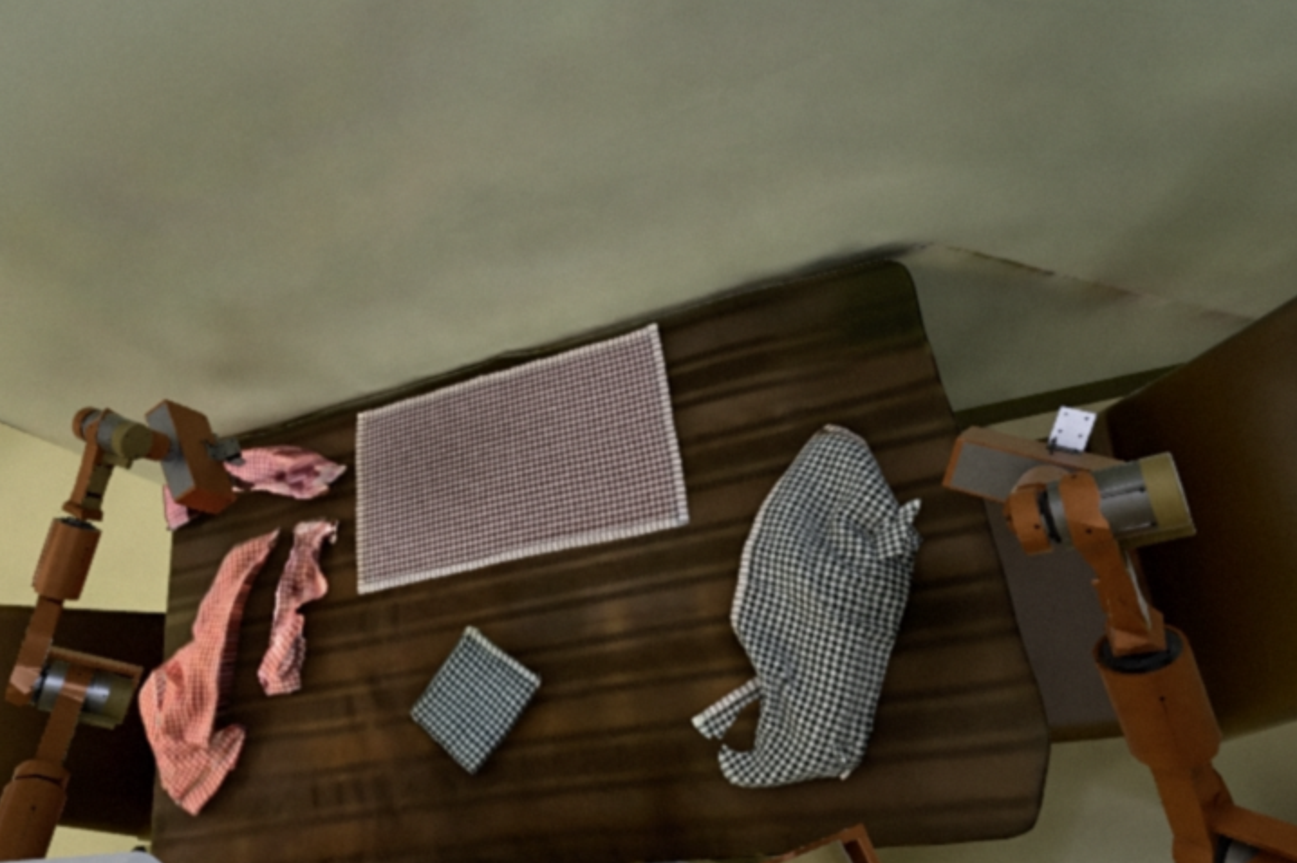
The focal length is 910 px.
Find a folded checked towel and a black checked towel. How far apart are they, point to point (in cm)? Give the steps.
Folded checked towel: at (457, 695), depth ≈ 124.2 cm
Black checked towel: at (839, 502), depth ≈ 109.1 cm
Difference across the image ≈ 53.7 cm
Depth difference = 124.2 - 109.1 = 15.1 cm
Straight-line distance = √(difference across the image² + depth difference²) = √(53.7² + 15.1²) = 55.8 cm
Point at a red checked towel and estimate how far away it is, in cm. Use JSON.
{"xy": [176, 692], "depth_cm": 141.7}
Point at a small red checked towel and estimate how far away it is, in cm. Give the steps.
Pixel: (300, 566)
Edges: (274, 694), (321, 516)
Span in pixels = √((321 - 274)² + (694 - 516)²) = 184 px
Real span ≈ 28.2 cm
Depth = focal length · real span / span in pixels = 910 · 28.2 / 184 = 139.5 cm
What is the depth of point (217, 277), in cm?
118.5
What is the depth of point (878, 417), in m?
1.13
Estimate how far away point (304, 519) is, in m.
1.47
